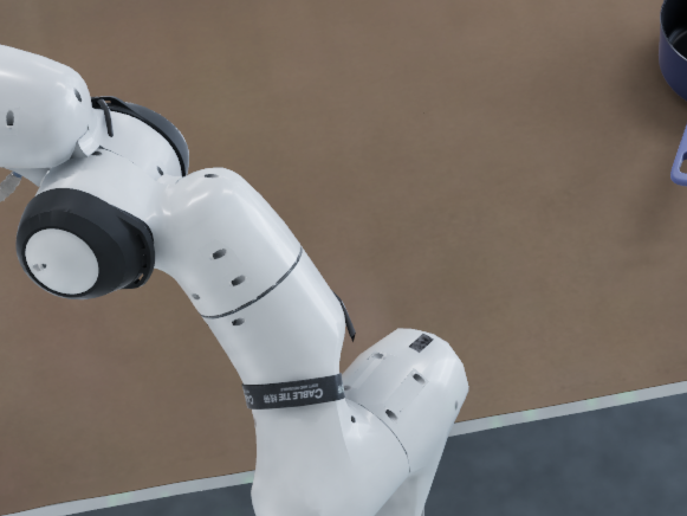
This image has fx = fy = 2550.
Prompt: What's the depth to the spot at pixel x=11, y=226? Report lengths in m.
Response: 2.82

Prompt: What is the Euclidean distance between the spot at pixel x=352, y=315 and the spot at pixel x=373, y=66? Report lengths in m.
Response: 0.36

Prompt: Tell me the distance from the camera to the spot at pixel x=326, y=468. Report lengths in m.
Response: 2.28

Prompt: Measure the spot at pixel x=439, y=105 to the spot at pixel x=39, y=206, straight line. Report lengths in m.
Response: 0.81

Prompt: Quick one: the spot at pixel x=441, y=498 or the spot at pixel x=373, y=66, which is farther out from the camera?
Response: spot at pixel x=441, y=498

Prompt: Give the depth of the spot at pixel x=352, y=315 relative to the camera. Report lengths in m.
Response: 2.73

